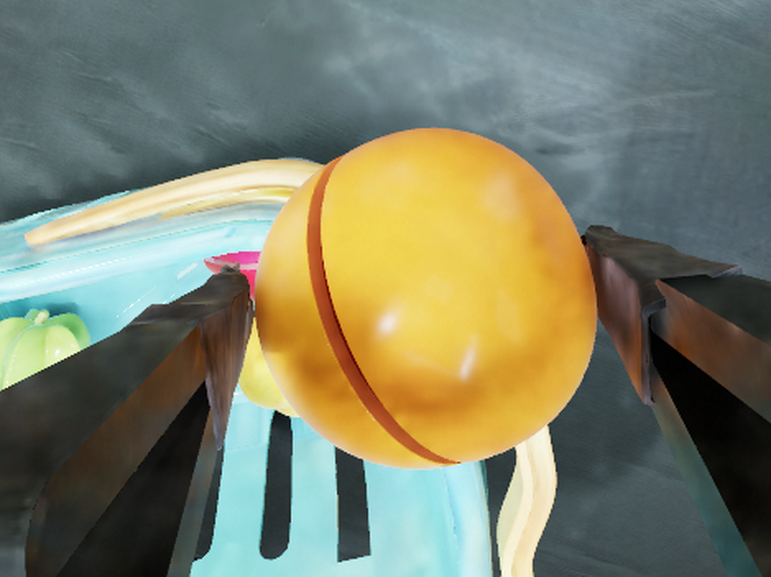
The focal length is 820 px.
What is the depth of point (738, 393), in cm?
10.0
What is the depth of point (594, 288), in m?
0.139
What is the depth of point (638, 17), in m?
0.304
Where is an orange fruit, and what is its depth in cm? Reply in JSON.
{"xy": [423, 285], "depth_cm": 11.7}
